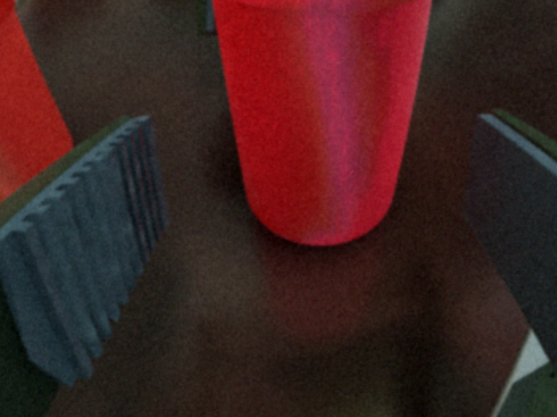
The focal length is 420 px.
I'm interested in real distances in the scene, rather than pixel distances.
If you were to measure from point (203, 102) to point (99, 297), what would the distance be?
0.12m

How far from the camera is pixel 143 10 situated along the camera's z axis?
0.713 ft

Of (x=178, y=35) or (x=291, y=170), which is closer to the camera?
(x=291, y=170)

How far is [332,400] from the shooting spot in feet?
0.30

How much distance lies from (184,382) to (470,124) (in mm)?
130

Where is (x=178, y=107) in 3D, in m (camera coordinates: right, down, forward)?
(-0.040, -0.040, 0.158)

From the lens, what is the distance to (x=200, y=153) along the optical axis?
0.14m

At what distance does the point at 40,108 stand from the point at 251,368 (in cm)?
10.5

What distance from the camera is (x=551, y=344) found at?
0.152ft

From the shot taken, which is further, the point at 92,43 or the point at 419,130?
the point at 92,43

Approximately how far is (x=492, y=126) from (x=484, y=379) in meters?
0.06

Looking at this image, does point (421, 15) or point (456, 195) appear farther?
point (456, 195)

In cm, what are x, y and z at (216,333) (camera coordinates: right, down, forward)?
(-1.6, 3.2, 10.3)

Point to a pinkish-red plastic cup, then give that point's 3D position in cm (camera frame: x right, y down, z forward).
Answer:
(348, 65), at (1.2, -2.5, 6.8)

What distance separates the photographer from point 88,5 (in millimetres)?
234

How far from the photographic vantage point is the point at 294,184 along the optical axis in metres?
0.10

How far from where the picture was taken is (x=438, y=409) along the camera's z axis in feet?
0.28

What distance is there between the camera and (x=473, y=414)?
0.277ft
